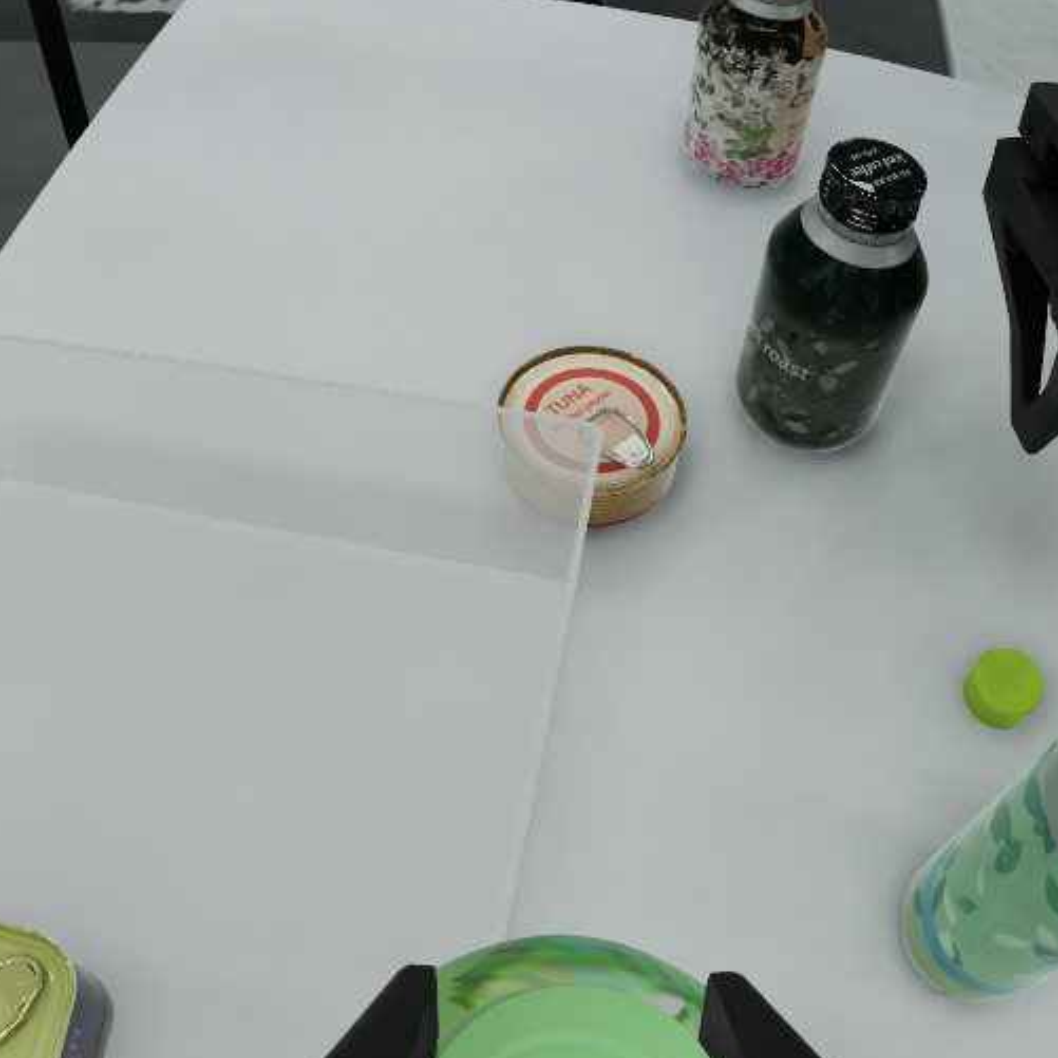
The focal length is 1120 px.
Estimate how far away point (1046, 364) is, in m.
0.512
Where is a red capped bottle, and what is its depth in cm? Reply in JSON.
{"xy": [733, 79], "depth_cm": 51.3}
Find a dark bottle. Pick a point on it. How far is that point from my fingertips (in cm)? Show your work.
Where the fingertips would meet: at (570, 1017), depth: about 10.2 cm
Dark bottle: at (814, 288), depth: about 39.8 cm
Forward = object depth - fingertip depth = 39.8 - 10.2 = 29.6 cm
Right of the fingertips: about 9.8 cm
Down from the fingertips: about -13.7 cm
Straight-line distance = sqrt(forward^2 + right^2 + down^2) = sqrt(29.6^2 + 9.8^2 + (-13.7)^2) = 34.1 cm
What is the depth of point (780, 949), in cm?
35.4
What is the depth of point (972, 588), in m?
0.437
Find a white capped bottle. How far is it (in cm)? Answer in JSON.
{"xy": [1016, 885], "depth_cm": 27.2}
